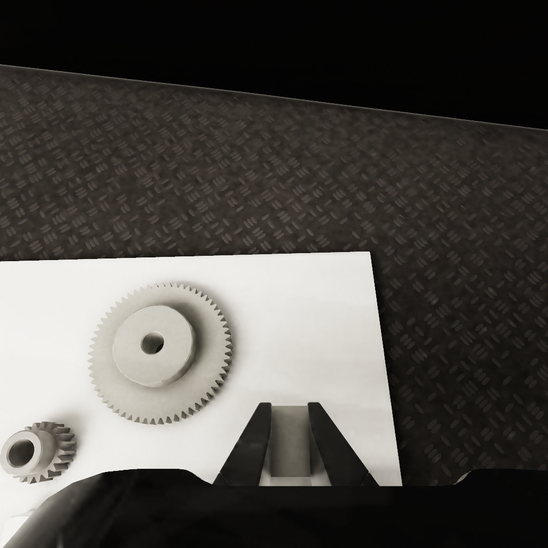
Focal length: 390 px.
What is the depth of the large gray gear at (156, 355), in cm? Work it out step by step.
Actual span ≈ 6.3 cm
Endpoints: (90, 383), (227, 326)
Span in the image = sqrt((227 - 90)^2 + (383 - 326)^2) = 148 px
Depth = focal length * actual span / span in the image = 390 * 6.3 / 148 = 16.6 cm
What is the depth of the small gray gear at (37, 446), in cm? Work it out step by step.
Actual span ≈ 2.3 cm
Endpoints: (33, 422), (43, 481)
Span in the image = sqrt((43 - 33)^2 + (481 - 422)^2) = 60 px
Depth = focal length * actual span / span in the image = 390 * 2.3 / 60 = 14.9 cm
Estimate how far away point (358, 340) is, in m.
0.185
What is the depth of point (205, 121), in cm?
24.5
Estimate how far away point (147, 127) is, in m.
0.243
